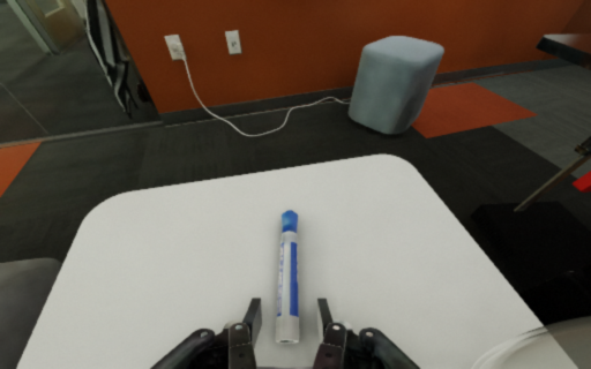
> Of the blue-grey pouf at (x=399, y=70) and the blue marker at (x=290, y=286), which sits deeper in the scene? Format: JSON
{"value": "blue-grey pouf"}
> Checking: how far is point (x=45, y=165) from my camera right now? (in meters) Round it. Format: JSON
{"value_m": 1.3}
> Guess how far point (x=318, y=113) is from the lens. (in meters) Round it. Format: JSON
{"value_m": 1.6}
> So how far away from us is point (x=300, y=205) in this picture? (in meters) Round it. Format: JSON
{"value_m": 0.3}
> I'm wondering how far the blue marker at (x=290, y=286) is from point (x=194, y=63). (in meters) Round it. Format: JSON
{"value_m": 1.5}
